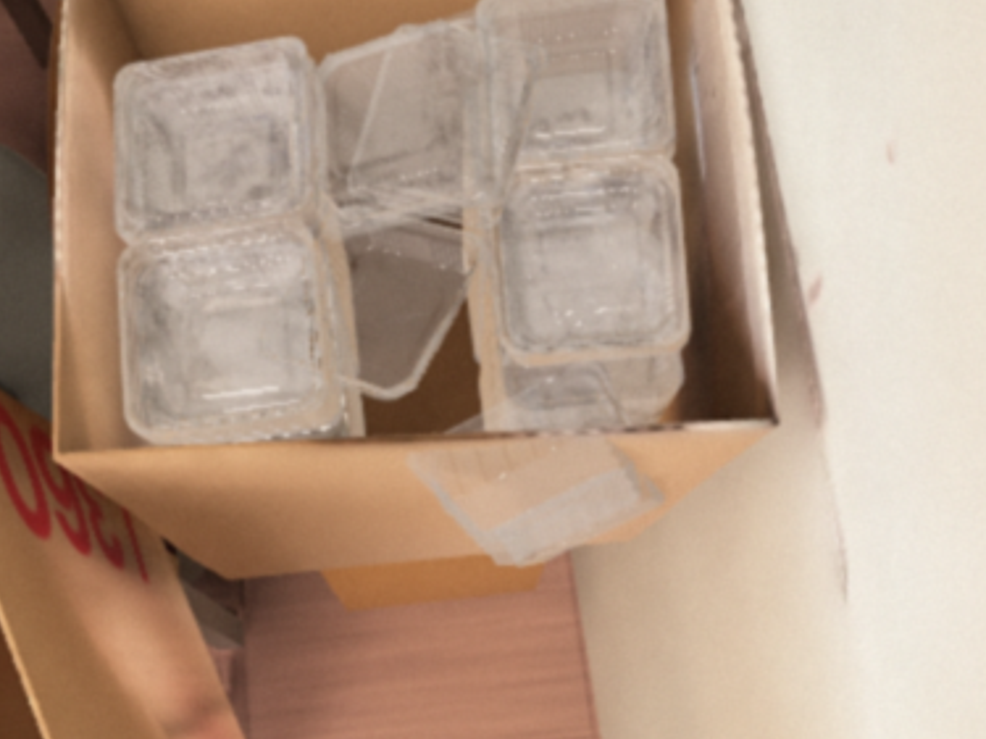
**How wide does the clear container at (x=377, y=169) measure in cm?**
9.3 centimetres

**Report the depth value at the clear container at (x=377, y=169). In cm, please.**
57.4 centimetres

